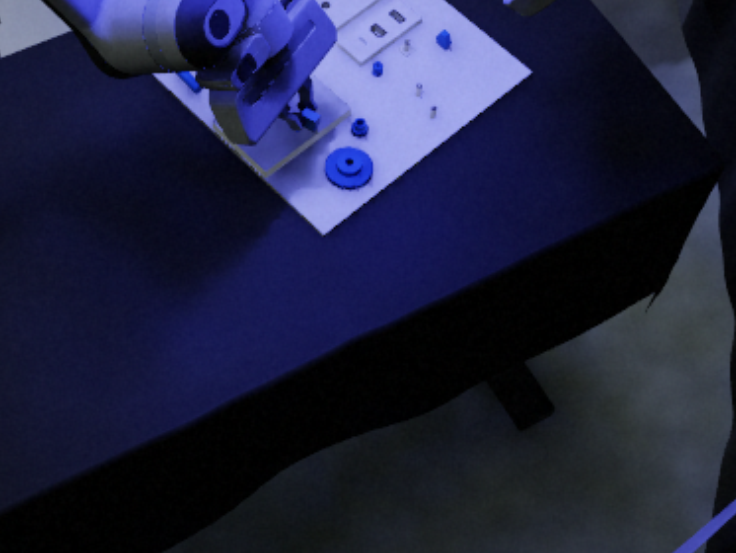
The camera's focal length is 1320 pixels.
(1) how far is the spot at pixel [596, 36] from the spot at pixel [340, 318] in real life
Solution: 0.57 metres.
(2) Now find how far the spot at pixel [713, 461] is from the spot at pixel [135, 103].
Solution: 1.23 metres.
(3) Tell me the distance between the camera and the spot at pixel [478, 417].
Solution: 2.36 metres.
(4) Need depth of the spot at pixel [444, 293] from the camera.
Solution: 1.62 metres.
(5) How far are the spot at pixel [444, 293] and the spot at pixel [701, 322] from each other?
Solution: 1.00 metres.
